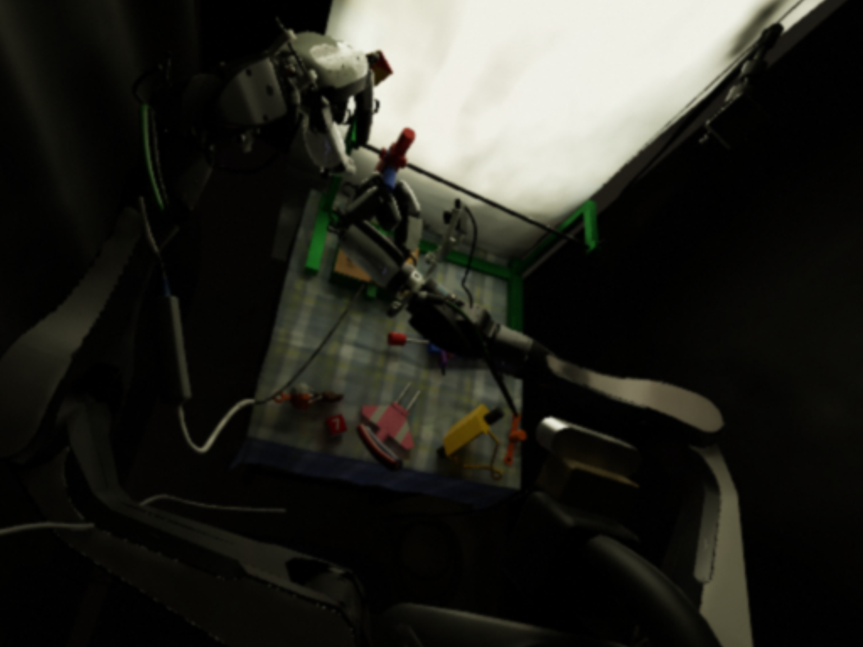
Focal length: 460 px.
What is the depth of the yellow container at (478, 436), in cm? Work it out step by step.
Real size ~ 10.2 cm
Endpoints: (467, 468), (488, 411)
Size in the image = sqrt((488 - 467)**2 + (468 - 411)**2) = 61 px
Distance from the camera = focal length * real size / size in the image = 460 * 10.2 / 61 = 76.9 cm
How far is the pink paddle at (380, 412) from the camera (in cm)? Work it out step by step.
Real size ~ 8.3 cm
Endpoints: (362, 410), (407, 416)
Size in the image = sqrt((407 - 362)**2 + (416 - 410)**2) = 45 px
Distance from the camera = focal length * real size / size in the image = 460 * 8.3 / 45 = 84.8 cm
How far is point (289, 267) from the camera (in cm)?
86.5
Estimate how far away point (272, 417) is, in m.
0.758
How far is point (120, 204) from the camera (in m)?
0.380
